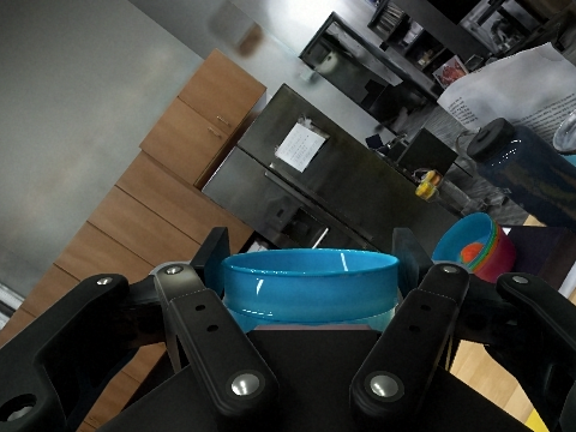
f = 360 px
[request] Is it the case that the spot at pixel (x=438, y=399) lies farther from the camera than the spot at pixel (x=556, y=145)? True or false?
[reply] False.
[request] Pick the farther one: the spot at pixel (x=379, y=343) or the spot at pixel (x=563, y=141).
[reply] The spot at pixel (x=563, y=141).
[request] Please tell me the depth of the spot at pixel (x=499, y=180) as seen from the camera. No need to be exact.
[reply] ~0.50m.
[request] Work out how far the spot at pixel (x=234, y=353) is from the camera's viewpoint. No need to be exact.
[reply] ~0.07m.
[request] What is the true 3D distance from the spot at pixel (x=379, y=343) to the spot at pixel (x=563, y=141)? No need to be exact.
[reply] ~0.46m.
